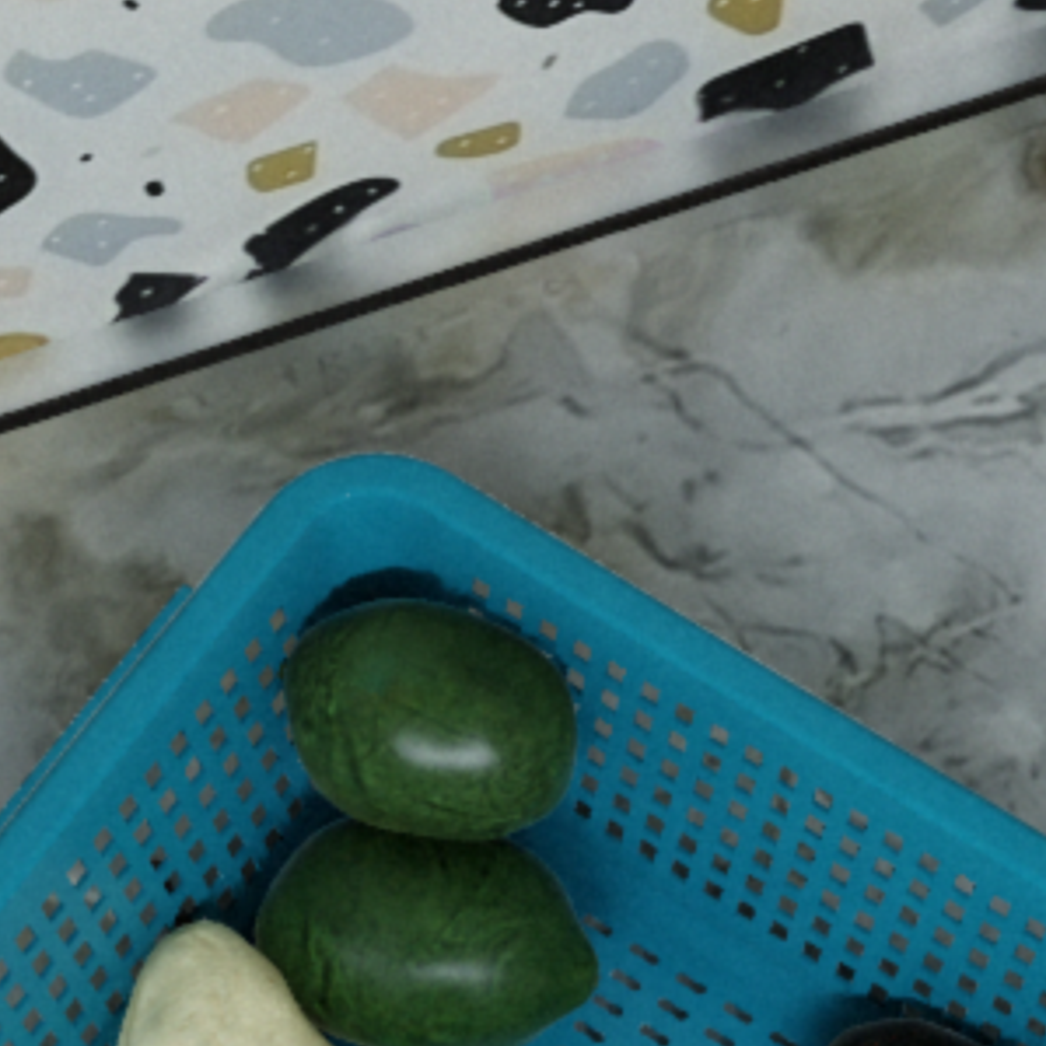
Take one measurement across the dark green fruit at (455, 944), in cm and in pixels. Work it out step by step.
Actual span ≈ 8.9 cm
Opposite edges: (256, 918), (597, 964)
Span in pixels = sqrt((597 - 256)^2 + (964 - 918)^2) = 344 px
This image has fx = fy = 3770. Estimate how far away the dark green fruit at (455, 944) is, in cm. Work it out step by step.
Depth = focal length * actual span / span in pixels = 3770 * 8.9 / 344 = 97.5 cm
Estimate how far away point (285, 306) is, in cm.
112.8
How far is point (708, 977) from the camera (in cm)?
102.6
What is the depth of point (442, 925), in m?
0.962
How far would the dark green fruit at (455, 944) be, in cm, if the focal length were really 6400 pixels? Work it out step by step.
Depth = focal length * actual span / span in pixels = 6400 * 8.9 / 344 = 165.6 cm
